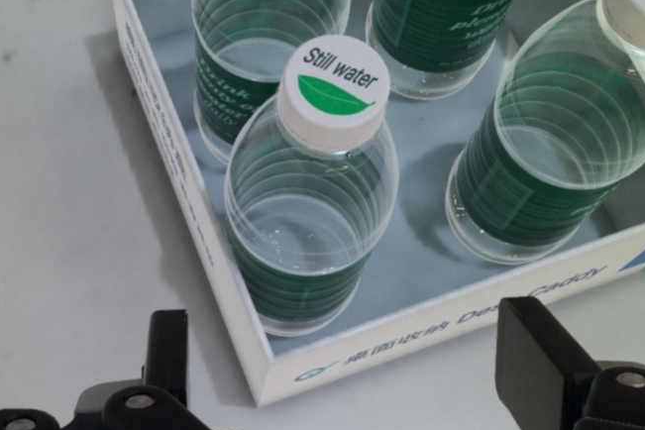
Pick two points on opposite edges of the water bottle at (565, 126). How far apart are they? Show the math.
Physical span ≈ 5.9 cm
Edges: (497, 87), (638, 168)
Apparent span = sqrt((638 - 497)^2 + (168 - 87)^2) = 163 px
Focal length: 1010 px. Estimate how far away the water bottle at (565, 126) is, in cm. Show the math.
Depth = focal length * physical span / apparent span = 1010 * 5.9 / 163 = 36.6 cm
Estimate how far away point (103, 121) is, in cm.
50.6
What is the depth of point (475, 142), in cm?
42.3
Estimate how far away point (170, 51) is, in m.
0.515
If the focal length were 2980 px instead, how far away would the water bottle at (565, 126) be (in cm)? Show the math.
Depth = focal length * physical span / apparent span = 2980 * 5.9 / 163 = 107.9 cm
